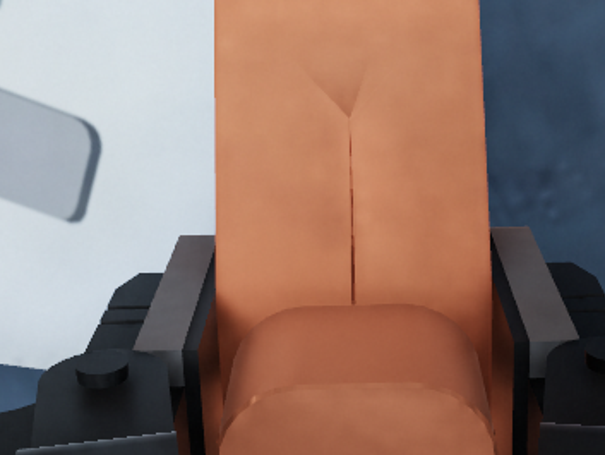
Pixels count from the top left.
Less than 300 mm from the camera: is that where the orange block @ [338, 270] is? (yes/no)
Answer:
Yes
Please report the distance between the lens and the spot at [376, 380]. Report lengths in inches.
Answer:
Around 4.6 in
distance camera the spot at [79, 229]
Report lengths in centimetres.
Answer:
Around 24.6 cm
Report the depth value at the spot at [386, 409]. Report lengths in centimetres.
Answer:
Around 11.7 cm
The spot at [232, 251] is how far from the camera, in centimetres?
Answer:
Around 13.6 cm
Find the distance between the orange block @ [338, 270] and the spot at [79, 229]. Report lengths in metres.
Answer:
Around 0.121 m
